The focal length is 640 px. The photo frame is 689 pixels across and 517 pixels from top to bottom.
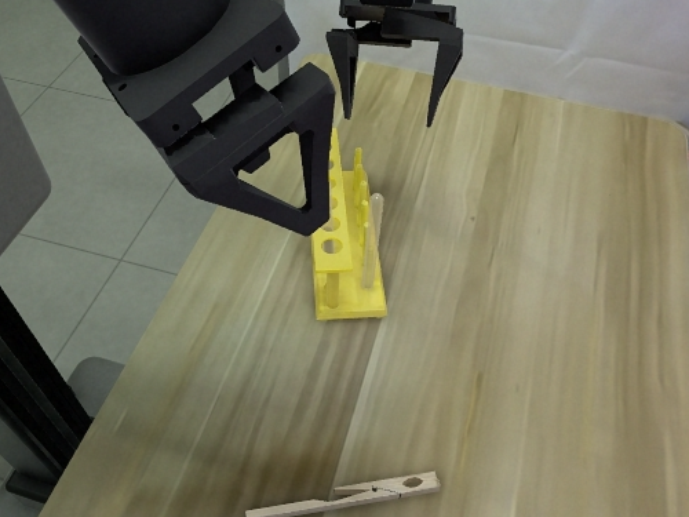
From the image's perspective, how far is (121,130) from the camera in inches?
80.25

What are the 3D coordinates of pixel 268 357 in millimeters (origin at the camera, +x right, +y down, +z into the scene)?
(-83, 108, 692)

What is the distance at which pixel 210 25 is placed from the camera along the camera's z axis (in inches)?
9.14

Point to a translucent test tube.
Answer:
(372, 240)

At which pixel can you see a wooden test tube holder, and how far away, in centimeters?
[398, 484], 59.5 centimeters

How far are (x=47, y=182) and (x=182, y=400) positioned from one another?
252 mm

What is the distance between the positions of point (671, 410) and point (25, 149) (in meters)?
0.68

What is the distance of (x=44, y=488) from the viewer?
41.48 inches

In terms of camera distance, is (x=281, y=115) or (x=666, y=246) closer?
(x=281, y=115)

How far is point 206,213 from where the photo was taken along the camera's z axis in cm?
182.3

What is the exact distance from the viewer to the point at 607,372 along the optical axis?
689mm

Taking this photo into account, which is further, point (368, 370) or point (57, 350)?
point (57, 350)

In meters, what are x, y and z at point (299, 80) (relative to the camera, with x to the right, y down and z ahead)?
(-0.017, -0.068, 0.243)

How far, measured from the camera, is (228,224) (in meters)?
0.81

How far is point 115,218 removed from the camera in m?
1.80

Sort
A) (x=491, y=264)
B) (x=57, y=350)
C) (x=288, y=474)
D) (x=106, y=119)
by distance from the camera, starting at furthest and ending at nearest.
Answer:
(x=106, y=119) → (x=57, y=350) → (x=491, y=264) → (x=288, y=474)

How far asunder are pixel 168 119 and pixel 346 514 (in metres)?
0.47

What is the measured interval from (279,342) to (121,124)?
1585 mm

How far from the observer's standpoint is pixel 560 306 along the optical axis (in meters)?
0.74
